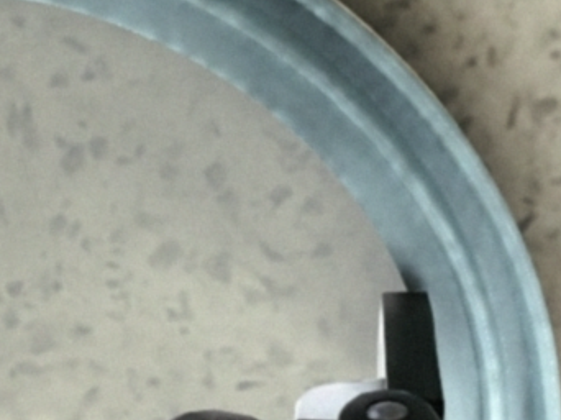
Could you tell me how far apart point (479, 271) and point (417, 274) really are? -> 0.010 metres
What is the distance between the camera and point (284, 94)? -> 0.156 metres
How long would a straight line from point (284, 94) to point (442, 319) be? -> 0.044 metres
